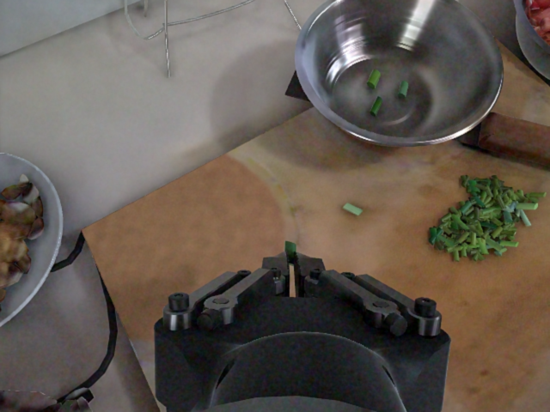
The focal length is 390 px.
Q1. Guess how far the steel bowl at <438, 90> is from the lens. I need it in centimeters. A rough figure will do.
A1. 36 cm

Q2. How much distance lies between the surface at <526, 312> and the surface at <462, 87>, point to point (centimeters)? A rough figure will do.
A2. 19 cm

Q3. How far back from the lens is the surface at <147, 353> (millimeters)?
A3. 291 mm

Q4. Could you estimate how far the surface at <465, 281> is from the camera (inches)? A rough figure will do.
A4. 12 in

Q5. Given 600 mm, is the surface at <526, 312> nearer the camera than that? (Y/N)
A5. Y

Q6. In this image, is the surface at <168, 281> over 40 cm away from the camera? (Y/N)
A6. N

